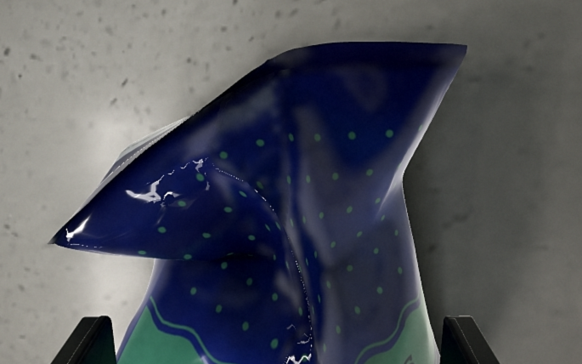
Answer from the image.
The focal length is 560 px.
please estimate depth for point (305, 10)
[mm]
I'd say 210 millimeters.
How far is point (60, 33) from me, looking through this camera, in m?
0.212 meters.
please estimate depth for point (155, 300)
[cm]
Somewhere near 18.0 centimeters.
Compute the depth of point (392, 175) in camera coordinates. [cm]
The camera is 17.4 centimeters from point (392, 175).
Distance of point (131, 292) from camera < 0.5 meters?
Yes
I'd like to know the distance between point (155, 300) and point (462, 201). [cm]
Looks like 11.8 centimeters.
